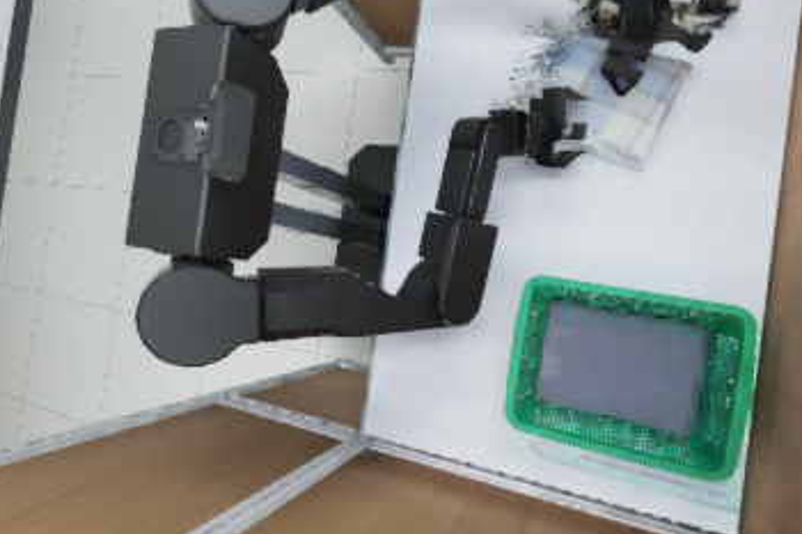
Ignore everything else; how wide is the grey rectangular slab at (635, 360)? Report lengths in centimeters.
roughly 17.9 cm
